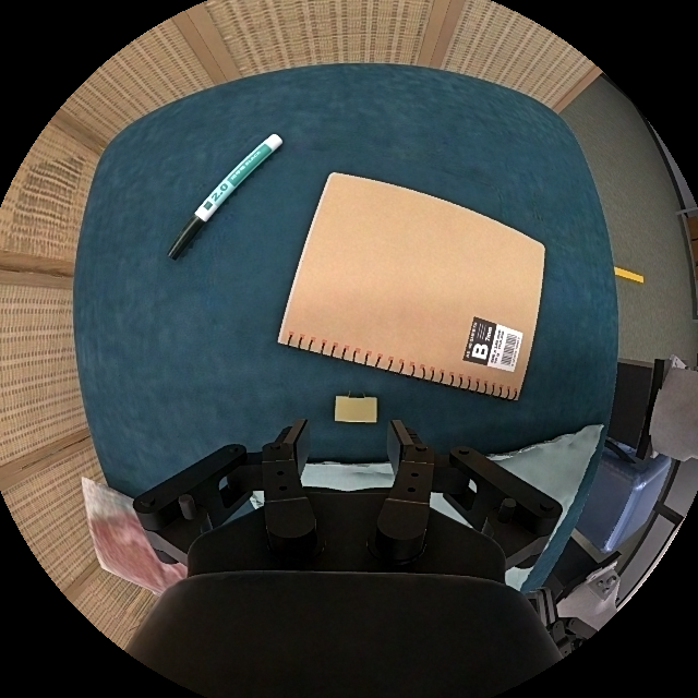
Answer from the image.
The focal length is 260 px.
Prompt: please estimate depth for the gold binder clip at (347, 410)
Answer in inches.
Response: ~7.7 inches

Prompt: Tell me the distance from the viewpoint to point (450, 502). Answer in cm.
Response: ~9.4 centimeters

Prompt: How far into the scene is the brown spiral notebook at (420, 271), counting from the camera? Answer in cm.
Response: ~18.7 centimeters

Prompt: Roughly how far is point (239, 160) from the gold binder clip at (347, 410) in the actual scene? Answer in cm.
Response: ~24.9 centimeters

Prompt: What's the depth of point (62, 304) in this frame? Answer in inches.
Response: ~13.4 inches

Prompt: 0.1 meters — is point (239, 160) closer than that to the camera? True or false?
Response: false

